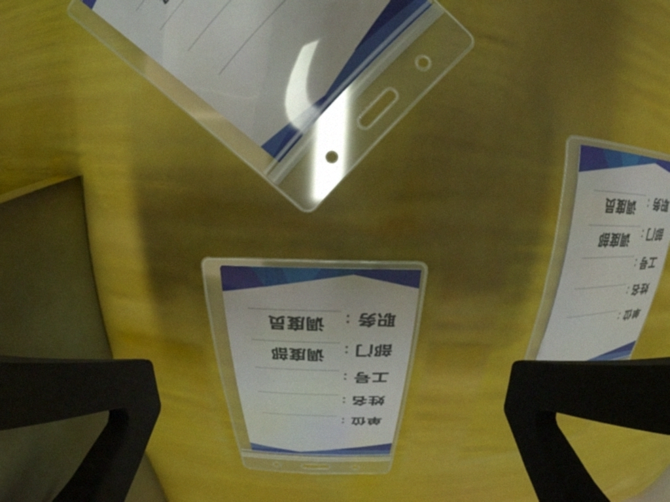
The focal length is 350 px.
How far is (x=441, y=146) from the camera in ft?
0.32

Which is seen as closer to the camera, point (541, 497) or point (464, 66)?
point (541, 497)

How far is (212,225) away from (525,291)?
0.11m

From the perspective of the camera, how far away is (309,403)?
132 millimetres

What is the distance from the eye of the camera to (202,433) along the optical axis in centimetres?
14.5

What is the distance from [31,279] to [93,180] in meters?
0.04

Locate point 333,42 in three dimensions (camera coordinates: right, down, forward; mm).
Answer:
(0, -58, 85)

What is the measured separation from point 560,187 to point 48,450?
7.89 inches

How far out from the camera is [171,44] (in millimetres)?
84

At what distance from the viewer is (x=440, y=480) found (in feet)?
0.53

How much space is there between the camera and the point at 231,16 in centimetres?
8.1

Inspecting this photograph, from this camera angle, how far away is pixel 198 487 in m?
0.17

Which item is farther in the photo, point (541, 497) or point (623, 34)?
point (623, 34)

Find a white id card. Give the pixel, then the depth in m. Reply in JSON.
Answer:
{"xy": [325, 376], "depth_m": 0.126}

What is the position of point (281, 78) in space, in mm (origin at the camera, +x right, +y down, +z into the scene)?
(-15, -49, 89)

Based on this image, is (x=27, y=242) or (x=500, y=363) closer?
(x=27, y=242)

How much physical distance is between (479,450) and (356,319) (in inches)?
4.35

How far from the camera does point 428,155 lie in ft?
0.33
